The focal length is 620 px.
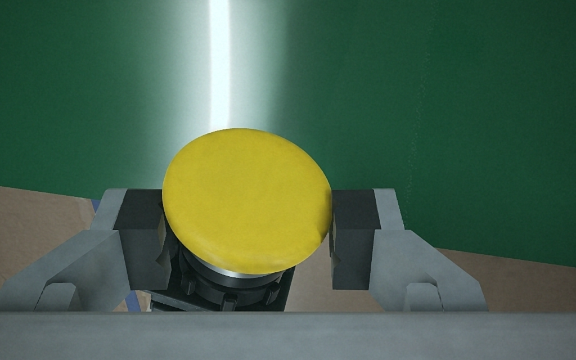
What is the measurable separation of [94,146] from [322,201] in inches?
5.17

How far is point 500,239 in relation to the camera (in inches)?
9.02

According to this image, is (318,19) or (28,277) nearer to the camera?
(28,277)

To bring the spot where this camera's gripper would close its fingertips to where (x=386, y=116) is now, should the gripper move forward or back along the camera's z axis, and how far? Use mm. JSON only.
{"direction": "forward", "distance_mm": 54}

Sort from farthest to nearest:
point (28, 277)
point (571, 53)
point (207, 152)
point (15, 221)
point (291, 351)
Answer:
point (15, 221)
point (571, 53)
point (207, 152)
point (28, 277)
point (291, 351)

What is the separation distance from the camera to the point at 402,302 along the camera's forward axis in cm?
12.8

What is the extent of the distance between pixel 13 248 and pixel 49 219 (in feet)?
0.183

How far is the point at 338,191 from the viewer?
0.463 ft

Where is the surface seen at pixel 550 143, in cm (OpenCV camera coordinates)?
(8.4, -1.2, 19.9)

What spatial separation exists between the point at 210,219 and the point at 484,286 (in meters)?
0.271

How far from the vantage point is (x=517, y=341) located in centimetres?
9.3

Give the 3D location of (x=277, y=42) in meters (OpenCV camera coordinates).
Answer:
(-0.003, -0.043, 0.194)

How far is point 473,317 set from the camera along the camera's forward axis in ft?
0.323

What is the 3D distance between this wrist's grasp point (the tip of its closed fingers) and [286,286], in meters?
0.028

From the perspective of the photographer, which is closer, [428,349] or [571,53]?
[428,349]

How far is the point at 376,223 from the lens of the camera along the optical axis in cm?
13.1

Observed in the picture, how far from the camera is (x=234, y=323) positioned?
97 millimetres

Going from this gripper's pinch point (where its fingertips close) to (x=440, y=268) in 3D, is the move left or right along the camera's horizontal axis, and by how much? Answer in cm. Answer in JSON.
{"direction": "right", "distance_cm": 3.8}

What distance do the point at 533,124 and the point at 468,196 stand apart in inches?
1.43

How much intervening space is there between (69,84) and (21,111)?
28 millimetres

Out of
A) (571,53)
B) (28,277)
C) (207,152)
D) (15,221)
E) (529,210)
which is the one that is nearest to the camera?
(28,277)

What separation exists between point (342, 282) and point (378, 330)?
4.4cm

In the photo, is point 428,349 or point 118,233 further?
point 118,233

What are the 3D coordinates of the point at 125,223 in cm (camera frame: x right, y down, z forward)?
(-3.4, 0.9, 13.1)

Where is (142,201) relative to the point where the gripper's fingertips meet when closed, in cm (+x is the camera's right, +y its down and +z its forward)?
(-2.4, -0.2, -1.2)

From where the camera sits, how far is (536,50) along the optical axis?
0.178 m

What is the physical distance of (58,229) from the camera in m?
0.410
